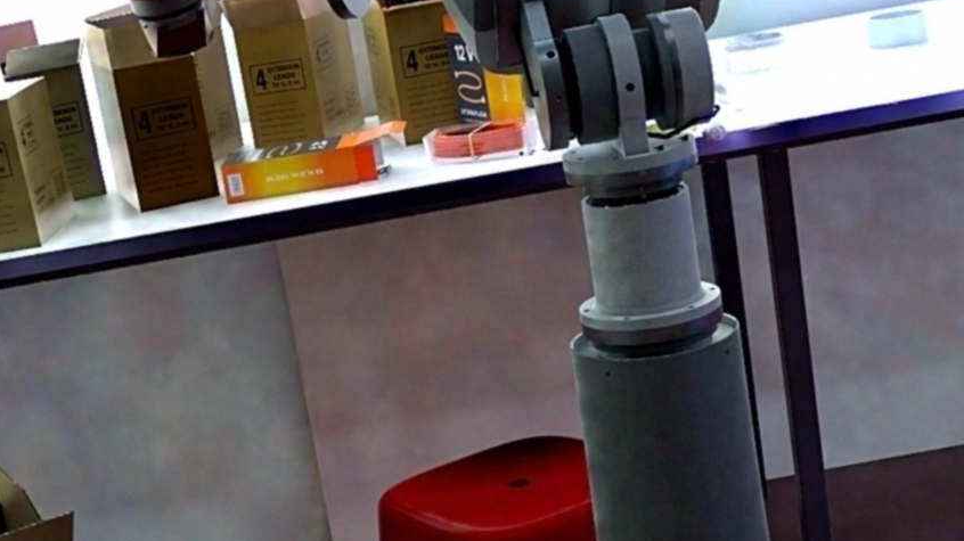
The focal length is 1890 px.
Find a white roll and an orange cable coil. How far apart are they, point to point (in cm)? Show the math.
White roll: at (777, 55), depth: about 285.5 cm
Orange cable coil: at (485, 140), depth: about 251.9 cm
Difference in the image plane: about 48.9 cm
Depth difference = 285.5 - 251.9 = 33.6 cm
Total distance = sqrt(difference in the image plane^2 + depth difference^2) = sqrt(48.9^2 + 33.6^2) = 59.3 cm
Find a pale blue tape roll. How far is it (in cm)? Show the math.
Pixel: (889, 29)
Edges: (866, 32), (928, 25)
Size in the image = sqrt((928 - 866)^2 + (32 - 25)^2) = 62 px
Actual size: about 9.2 cm
Depth = focal length * actual size / size in the image = 1890 * 9.2 / 62 = 280.5 cm
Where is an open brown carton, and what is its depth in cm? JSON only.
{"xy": [143, 83], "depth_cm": 255.0}
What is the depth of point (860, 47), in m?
2.934
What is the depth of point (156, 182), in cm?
258.3
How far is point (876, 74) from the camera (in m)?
2.657
